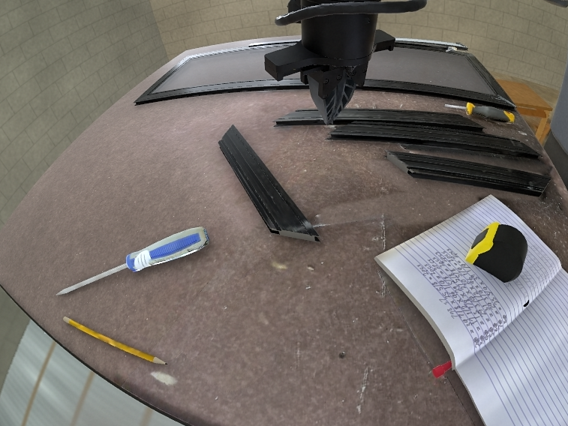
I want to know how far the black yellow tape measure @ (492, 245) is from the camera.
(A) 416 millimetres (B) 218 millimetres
(B)
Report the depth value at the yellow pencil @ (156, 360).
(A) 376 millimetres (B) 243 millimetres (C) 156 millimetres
(B)
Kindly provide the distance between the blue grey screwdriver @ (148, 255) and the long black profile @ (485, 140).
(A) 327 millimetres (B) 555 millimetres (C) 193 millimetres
(B)
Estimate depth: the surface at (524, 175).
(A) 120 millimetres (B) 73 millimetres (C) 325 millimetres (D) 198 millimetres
(C)
